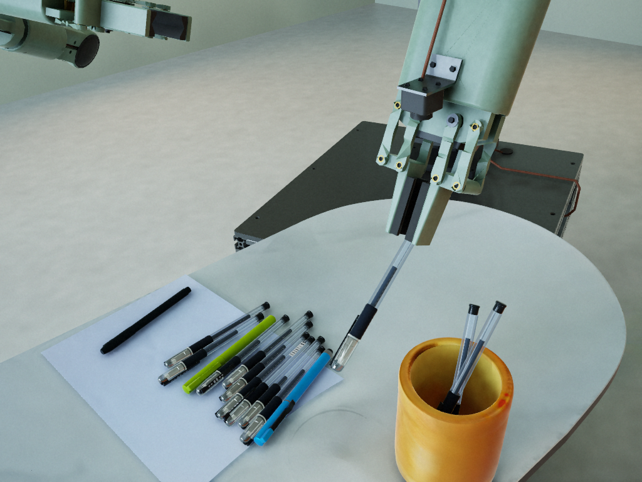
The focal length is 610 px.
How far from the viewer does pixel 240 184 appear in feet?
6.868

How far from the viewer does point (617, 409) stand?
1200 millimetres

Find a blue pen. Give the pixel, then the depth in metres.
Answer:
[313,369], 0.663 metres

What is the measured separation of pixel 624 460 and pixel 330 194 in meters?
0.733

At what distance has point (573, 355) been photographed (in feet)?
2.224

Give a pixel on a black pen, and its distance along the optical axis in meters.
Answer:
[173, 301], 0.782 meters

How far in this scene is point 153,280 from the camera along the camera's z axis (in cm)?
164.4

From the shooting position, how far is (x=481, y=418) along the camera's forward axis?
471mm

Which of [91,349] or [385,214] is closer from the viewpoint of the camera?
[91,349]

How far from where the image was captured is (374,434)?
60.1 centimetres

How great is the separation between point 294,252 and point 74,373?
0.334 meters

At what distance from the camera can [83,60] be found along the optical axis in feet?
3.293

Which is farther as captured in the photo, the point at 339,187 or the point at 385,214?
the point at 339,187

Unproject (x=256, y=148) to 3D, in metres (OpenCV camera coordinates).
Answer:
(-0.250, -0.357, 2.343)

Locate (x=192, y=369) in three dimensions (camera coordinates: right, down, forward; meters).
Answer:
(-0.145, 0.146, 0.686)

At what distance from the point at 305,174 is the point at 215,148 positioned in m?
1.146

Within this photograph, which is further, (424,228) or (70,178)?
(70,178)

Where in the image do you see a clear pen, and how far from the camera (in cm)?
(382,291), 50.6 cm

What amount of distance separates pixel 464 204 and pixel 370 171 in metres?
0.361

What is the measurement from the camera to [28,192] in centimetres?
212.8
